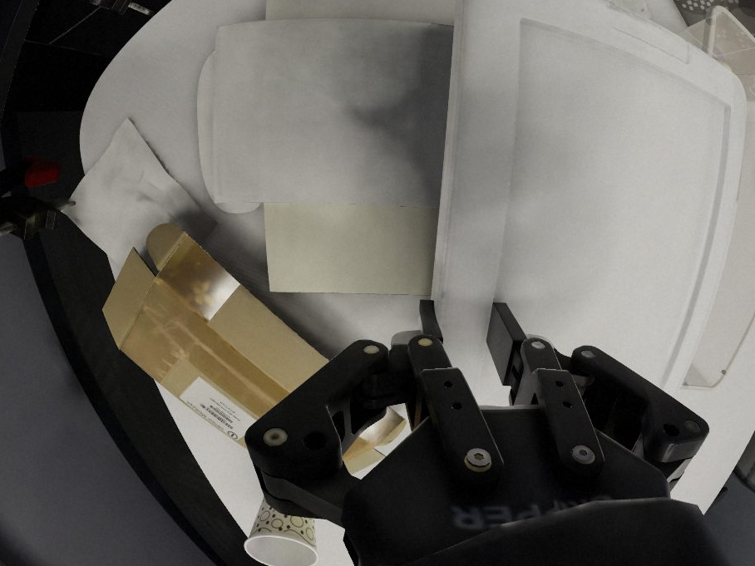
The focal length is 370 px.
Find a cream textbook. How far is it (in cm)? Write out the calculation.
Position in the image: (303, 263)
Edge pixels: (349, 293), (351, 204)
Size in the image = sqrt((351 - 349)^2 + (293 - 204)^2) = 89 px
True size ≈ 7.1 cm
Depth = focal length * true size / size in the image = 370 * 7.1 / 89 = 29.5 cm
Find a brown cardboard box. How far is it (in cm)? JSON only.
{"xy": [188, 356], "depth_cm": 29.4}
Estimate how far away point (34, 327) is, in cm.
89.5
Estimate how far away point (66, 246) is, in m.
0.968
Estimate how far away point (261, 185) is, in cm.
25.7
